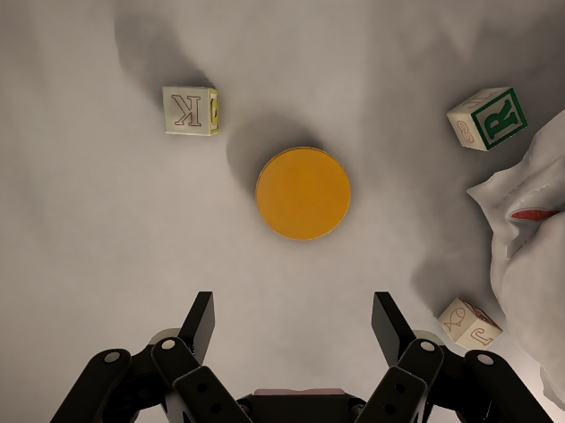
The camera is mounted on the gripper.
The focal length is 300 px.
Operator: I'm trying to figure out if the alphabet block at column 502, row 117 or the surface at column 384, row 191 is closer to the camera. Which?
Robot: alphabet block at column 502, row 117
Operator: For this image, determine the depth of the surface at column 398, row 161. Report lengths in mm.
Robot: 239
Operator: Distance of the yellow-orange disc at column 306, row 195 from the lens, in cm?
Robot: 22.6
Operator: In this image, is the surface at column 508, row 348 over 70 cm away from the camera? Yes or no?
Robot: no
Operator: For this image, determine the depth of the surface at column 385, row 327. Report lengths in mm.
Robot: 141
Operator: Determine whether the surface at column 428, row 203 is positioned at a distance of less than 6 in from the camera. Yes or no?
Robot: no
